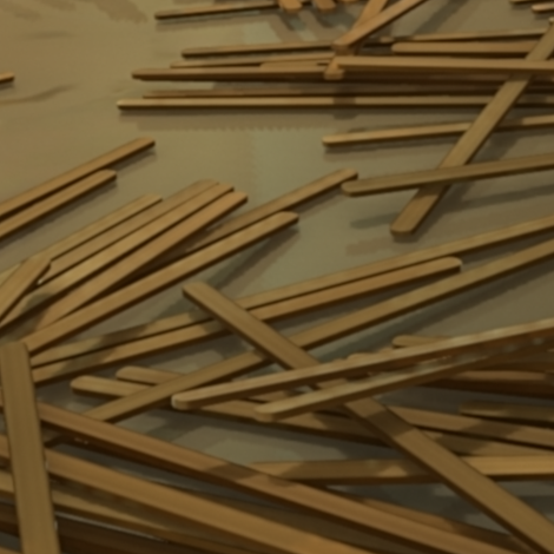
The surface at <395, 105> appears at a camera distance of 0.453 m.
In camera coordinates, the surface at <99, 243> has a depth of 0.385 m.
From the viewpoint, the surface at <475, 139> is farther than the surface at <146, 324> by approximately 0.068 m.
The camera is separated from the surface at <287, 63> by 0.491 m.
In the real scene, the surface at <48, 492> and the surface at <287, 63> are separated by 0.241 m, point to point.
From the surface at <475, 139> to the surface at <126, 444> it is 0.151 m.
